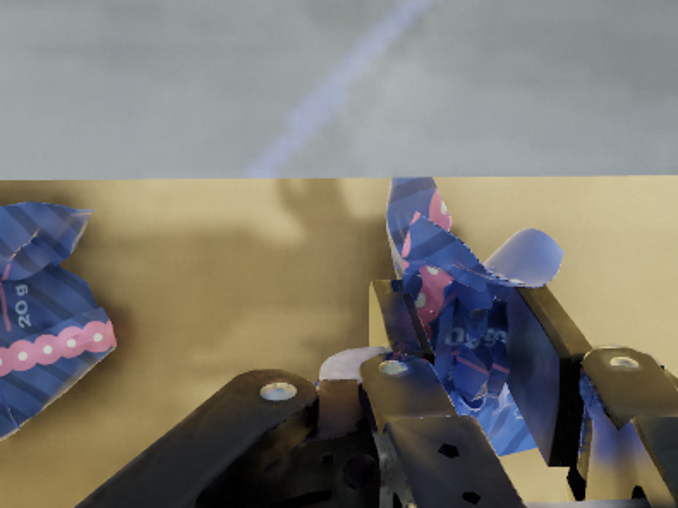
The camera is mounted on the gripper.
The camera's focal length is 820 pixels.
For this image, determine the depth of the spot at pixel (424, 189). 15.3 cm
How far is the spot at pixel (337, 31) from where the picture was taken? 4.7 cm
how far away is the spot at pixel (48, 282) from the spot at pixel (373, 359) 8.6 cm
